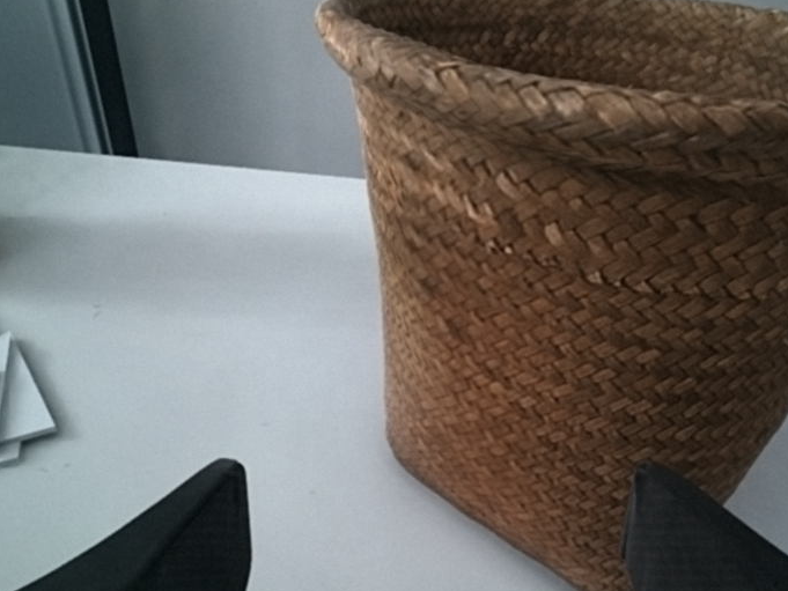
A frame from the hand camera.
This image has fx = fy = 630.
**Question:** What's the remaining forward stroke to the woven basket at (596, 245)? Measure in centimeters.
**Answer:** About 8.6 cm.

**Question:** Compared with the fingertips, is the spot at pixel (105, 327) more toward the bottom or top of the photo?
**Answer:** Top.

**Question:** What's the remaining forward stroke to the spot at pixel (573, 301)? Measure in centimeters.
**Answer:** About 9.6 cm.

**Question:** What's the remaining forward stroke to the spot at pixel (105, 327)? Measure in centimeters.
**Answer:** About 32.2 cm.

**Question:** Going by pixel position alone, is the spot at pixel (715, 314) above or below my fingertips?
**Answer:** Above.

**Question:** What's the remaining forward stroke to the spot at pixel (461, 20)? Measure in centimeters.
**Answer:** About 27.3 cm.

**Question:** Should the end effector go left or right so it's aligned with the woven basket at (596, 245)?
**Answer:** Right.

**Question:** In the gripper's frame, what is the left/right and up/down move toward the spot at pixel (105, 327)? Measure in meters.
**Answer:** Left by 0.233 m and down by 0.086 m.

